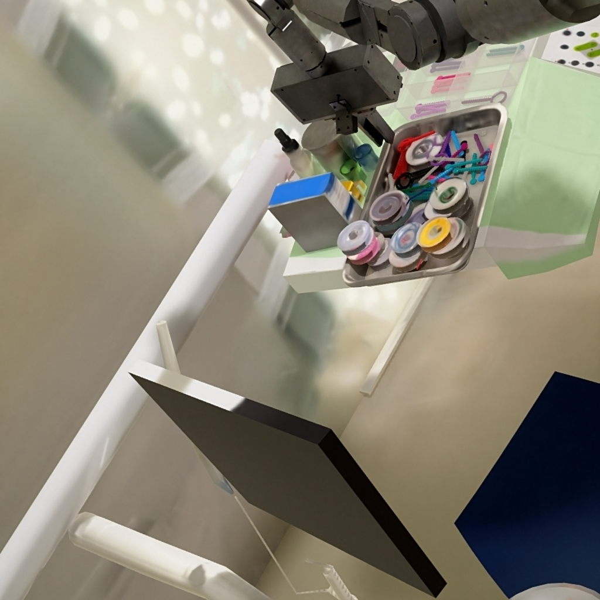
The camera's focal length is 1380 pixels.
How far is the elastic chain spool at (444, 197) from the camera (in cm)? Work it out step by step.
Actual size ≈ 5.8 cm
Edges: (430, 205), (468, 186)
Size in pixels = √((468 − 430)² + (205 − 186)²) = 42 px
Distance from the camera = focal length × actual size / size in pixels = 1380 × 5.8 / 42 = 190.6 cm
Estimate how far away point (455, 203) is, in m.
1.877
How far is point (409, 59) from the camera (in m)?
1.572
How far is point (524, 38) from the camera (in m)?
1.432
